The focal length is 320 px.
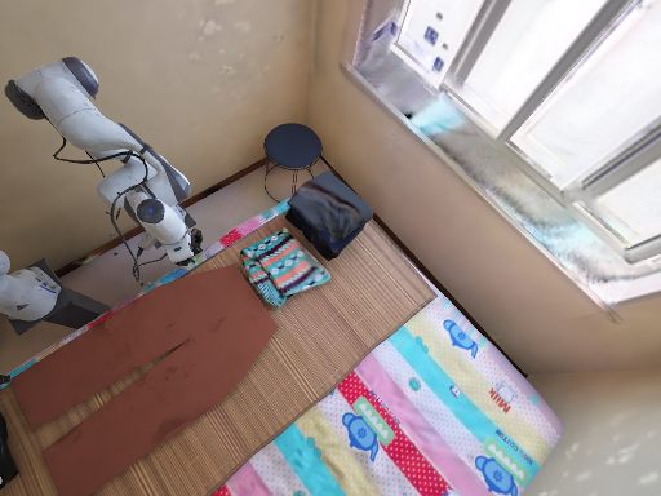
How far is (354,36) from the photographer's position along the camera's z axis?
146.0cm

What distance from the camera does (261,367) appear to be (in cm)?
126.5

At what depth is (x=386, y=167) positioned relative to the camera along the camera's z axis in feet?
5.934

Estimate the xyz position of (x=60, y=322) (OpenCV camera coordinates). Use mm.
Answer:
(-1196, 328, 1412)

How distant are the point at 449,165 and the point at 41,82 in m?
1.413

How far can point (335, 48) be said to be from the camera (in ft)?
5.250

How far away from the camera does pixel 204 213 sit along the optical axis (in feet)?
6.880

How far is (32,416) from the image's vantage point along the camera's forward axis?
1102 millimetres

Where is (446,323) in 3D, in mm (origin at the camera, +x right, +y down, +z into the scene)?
(509, 333, 1406)

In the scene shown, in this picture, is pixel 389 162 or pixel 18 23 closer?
pixel 18 23

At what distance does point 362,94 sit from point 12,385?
1.885 meters

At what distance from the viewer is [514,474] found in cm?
118.7

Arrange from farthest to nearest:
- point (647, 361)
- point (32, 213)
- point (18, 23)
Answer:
point (32, 213)
point (647, 361)
point (18, 23)

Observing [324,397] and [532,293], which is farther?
[532,293]

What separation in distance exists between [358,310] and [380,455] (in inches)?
21.31

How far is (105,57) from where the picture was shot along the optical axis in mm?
1157

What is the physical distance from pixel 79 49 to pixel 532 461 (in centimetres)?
220.5
